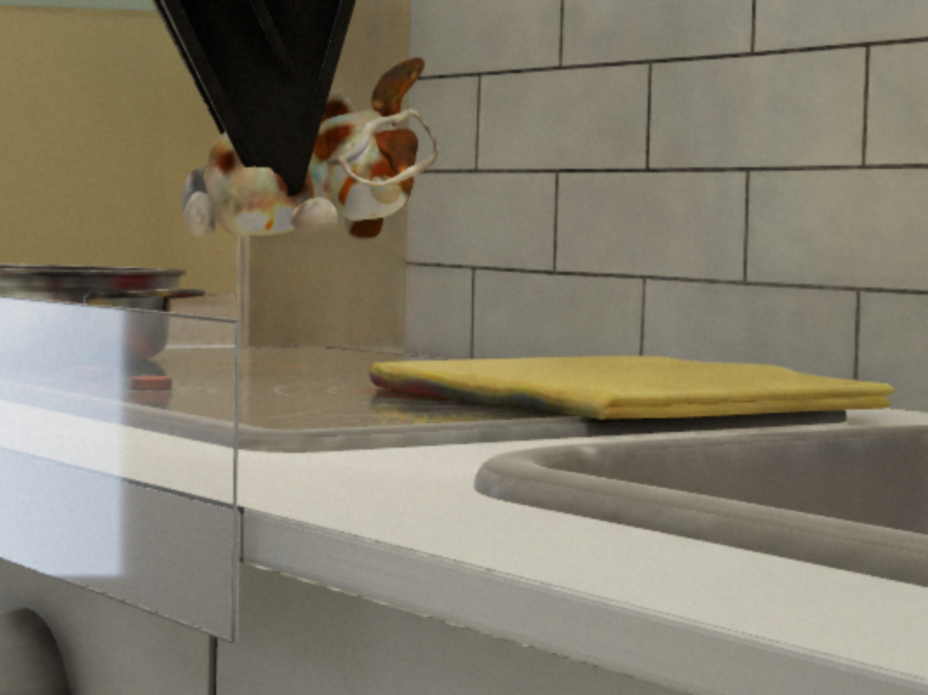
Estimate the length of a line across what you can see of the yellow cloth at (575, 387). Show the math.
Real span ≈ 14.1 cm
Edges: (383, 387), (892, 387)
Apparent span = 892 - 383 = 509 px
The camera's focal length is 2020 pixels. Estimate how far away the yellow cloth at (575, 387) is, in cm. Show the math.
Distance = focal length * real span / apparent span = 2020 * 14.1 / 509 = 56.0 cm
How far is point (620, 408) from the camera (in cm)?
50.3
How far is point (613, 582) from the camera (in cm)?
29.7
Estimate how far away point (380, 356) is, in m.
0.732
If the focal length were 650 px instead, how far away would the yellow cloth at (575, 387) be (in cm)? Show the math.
Distance = focal length * real span / apparent span = 650 * 14.1 / 509 = 18.0 cm
